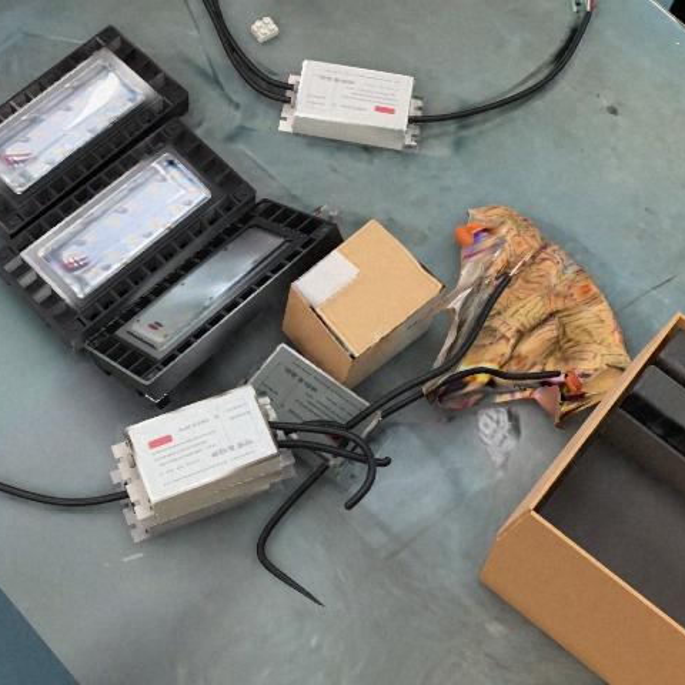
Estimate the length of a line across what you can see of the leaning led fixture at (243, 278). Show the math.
Real size: about 26.3 cm
Endpoints: (117, 381), (319, 217)
Size in pixels = sqrt((319 - 117)^2 + (381 - 217)^2) = 260 px
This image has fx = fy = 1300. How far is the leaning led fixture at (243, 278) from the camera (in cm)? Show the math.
Distance from the camera = focal length * real size / size in pixels = 1300 * 26.3 / 260 = 131.5 cm
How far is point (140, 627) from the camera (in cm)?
120.3
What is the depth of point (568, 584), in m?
1.084
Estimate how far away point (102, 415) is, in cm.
128.8
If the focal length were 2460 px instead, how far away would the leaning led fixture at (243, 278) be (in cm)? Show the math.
Distance from the camera = focal length * real size / size in pixels = 2460 * 26.3 / 260 = 248.8 cm
